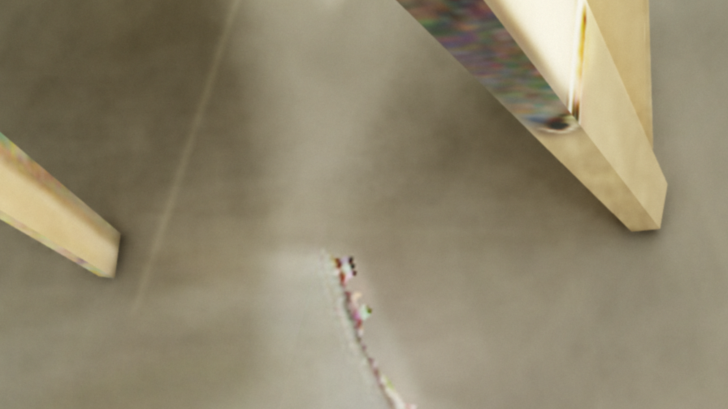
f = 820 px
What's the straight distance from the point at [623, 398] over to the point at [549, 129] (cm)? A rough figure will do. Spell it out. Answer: Twenty-two centimetres
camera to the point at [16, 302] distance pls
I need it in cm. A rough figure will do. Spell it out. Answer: Sixty-four centimetres
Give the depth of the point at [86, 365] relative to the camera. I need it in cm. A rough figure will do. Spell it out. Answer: Sixty centimetres
